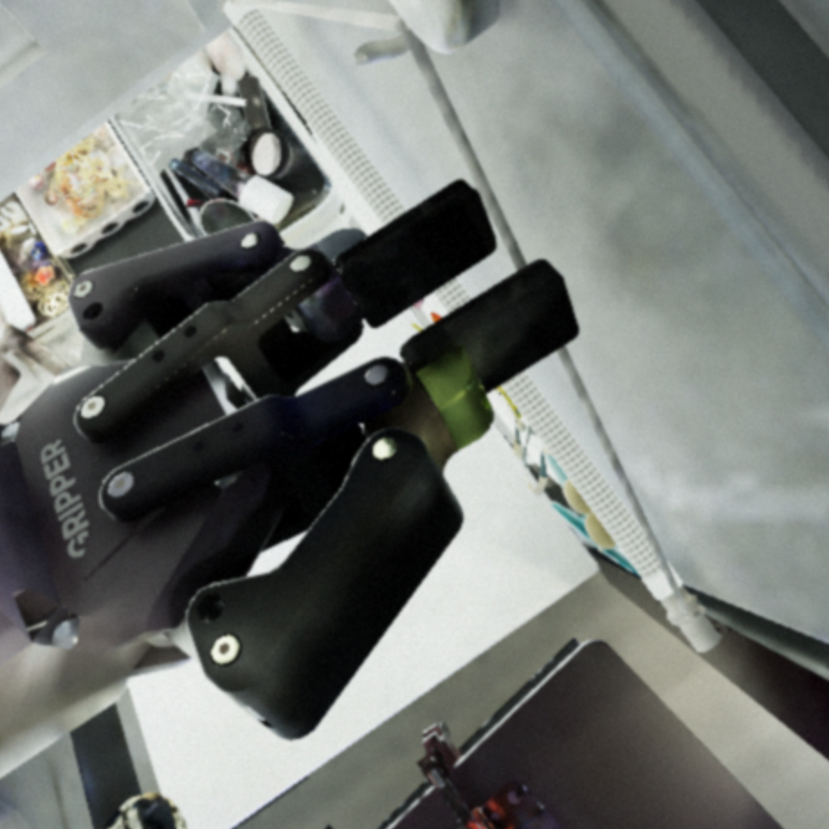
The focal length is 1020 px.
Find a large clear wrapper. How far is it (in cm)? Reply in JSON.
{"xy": [152, 116], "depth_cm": 99.1}
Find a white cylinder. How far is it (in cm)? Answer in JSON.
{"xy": [258, 202], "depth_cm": 94.1}
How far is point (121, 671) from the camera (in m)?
0.21
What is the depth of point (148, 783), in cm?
29.0
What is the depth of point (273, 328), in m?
0.25
